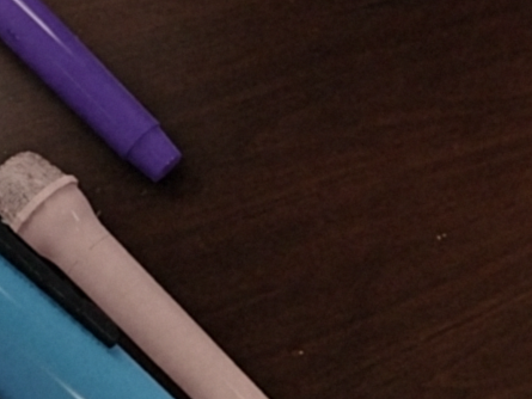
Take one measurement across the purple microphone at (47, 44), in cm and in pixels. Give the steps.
Actual size ≈ 3.3 cm
Edge pixels: (28, 66), (65, 26)
Size in the image = √((65 - 28)² + (66 - 26)²) = 54 px
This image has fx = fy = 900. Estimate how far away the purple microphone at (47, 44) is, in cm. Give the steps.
Depth = focal length · actual size / size in the image = 900 · 3.3 / 54 = 55.0 cm
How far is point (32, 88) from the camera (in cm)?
56.8
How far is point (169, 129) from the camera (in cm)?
58.1
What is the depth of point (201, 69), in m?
0.595
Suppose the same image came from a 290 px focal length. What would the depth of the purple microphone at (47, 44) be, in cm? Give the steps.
Depth = focal length · actual size / size in the image = 290 · 3.3 / 54 = 17.7 cm
